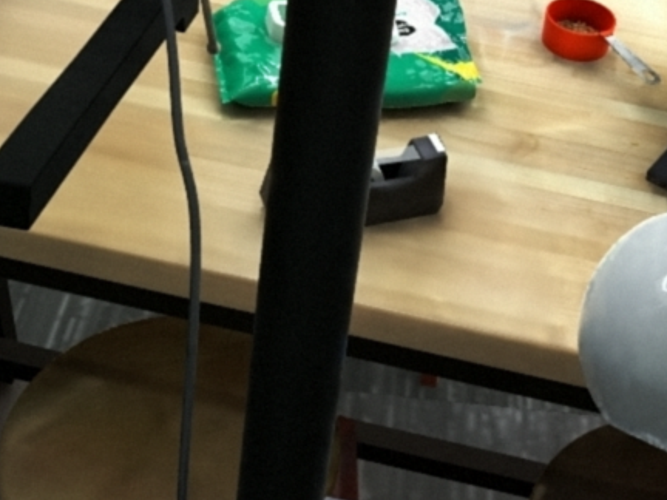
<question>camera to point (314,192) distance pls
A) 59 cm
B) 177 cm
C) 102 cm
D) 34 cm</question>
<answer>D) 34 cm</answer>
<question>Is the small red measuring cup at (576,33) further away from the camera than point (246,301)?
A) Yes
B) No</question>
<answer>A) Yes</answer>
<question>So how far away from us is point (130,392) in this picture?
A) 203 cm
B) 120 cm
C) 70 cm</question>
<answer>B) 120 cm</answer>
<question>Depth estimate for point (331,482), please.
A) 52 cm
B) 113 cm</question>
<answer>B) 113 cm</answer>
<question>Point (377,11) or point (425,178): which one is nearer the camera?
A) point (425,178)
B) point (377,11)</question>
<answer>B) point (377,11)</answer>
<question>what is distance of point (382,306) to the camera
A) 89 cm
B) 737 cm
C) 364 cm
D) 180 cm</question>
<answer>A) 89 cm</answer>
